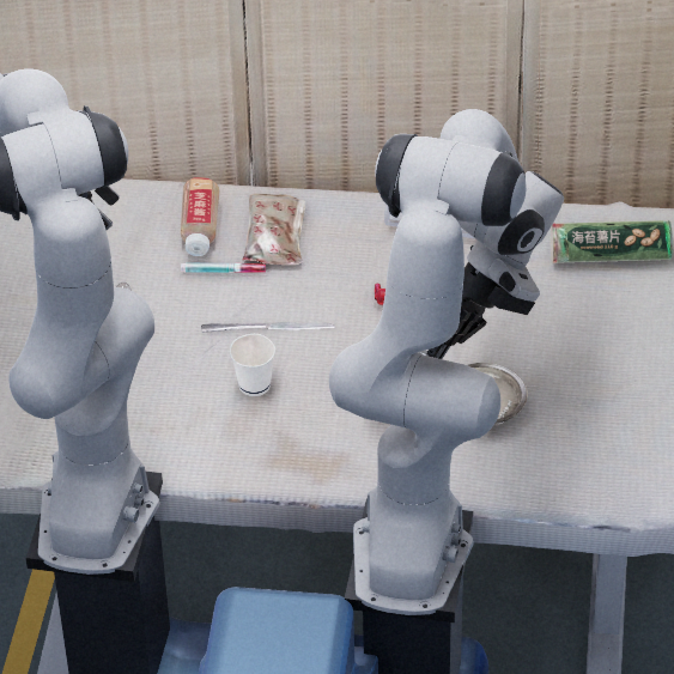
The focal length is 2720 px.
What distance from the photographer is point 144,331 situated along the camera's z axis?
408.2 cm

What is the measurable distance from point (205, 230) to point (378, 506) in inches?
29.66

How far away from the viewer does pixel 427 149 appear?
3870 mm

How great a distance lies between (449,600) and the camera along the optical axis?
4150 mm

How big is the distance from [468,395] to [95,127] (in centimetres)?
66.0

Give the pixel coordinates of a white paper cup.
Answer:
[253,369]

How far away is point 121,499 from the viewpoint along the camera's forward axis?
4.20m

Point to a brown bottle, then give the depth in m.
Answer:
(199, 193), 4.727 m

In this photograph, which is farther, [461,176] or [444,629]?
[444,629]

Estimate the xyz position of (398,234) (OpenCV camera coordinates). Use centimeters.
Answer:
(8.6, -14.6, 384.9)

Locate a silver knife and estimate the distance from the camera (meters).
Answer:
[222,328], 4.581 meters

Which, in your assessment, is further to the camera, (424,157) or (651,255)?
(651,255)

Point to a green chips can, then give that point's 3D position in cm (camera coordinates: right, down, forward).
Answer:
(631, 246), at (50.2, -15.5, 463.6)

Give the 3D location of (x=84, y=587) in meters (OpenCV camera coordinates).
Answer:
(-0.404, 0.401, 4.372)

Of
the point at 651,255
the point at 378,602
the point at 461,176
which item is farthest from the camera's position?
the point at 651,255

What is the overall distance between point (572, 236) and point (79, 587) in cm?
102.9

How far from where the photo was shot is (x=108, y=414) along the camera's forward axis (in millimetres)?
4119

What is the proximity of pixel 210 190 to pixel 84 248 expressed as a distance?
907mm

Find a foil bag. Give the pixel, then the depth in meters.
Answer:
[269, 235], 4.691 meters

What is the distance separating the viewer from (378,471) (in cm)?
411.2

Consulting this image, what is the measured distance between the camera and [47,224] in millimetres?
3843

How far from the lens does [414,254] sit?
382.8 centimetres
